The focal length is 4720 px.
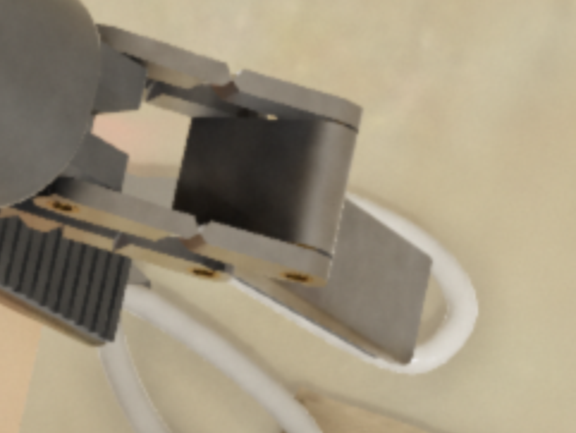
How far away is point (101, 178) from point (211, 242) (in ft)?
0.073

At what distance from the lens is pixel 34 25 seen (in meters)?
0.763

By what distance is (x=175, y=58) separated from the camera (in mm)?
796

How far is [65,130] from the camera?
0.772m

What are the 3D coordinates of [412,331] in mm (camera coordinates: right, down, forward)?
(23, 21, 873)

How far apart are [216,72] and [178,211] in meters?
0.025

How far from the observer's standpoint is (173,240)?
2.649 feet

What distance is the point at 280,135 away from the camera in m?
0.808

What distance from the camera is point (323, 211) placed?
2.628ft

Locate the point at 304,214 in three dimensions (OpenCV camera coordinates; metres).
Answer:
(0.003, 0.000, 0.800)

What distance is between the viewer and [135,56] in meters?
0.792

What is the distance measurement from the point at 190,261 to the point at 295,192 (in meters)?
0.022

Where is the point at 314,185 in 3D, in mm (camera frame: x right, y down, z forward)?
(4, -5, 802)

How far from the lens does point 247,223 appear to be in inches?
31.71

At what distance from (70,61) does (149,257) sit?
0.053m

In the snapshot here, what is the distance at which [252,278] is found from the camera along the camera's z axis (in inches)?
32.71
